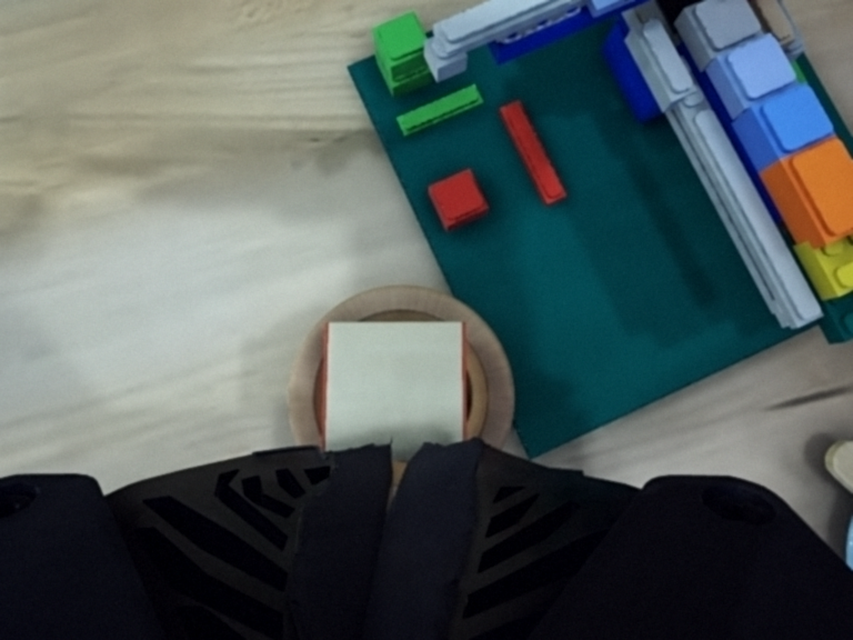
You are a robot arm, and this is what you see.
Lateral shift needed to align the end effector with the point at (711, 106) in mm?
Right by 84 millimetres
Is the point at (504, 449) right of the gripper or left of it?
Right
left or right of the gripper, the point at (147, 296)?
Left
What advance is still needed to bring the fingertips level with the point at (711, 106) in mm?
About 72 millimetres
how far is the point at (711, 106) off the gripper line vertically in the hand cam
Give it in mm.
Up by 61 millimetres
